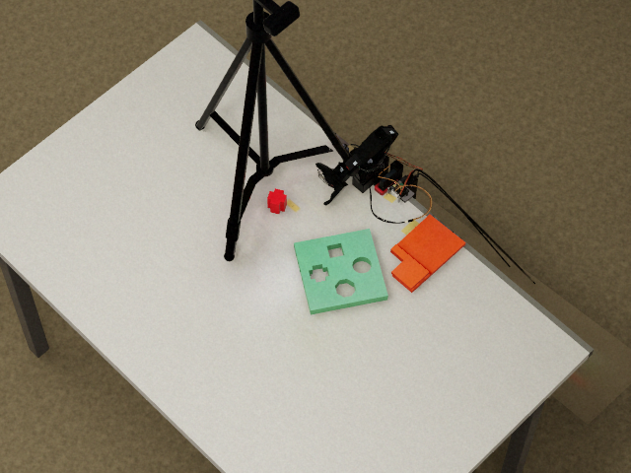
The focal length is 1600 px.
The z-distance from the camera to the red cross block at (278, 203) is 3.55 m.
Between the spot at (546, 115) and the orange stepped block at (416, 267), the nearer to the camera turns out to be the orange stepped block at (416, 267).
The range from the camera to the green board at (366, 289) is 3.47 m.
A string stretched from the spot at (184, 220) to the orange stepped block at (416, 267) would measure 0.53 m.
The vector from the green board at (366, 289) to the red cross block at (278, 203) has a length of 0.28 m.
The distance between the lens and the spot at (133, 298) is 3.48 m.
A string stretched from the spot at (243, 395) to the spot at (227, 323) would measure 0.17 m.
Seen from the camera, the spot at (227, 323) lies at a depth of 3.45 m.
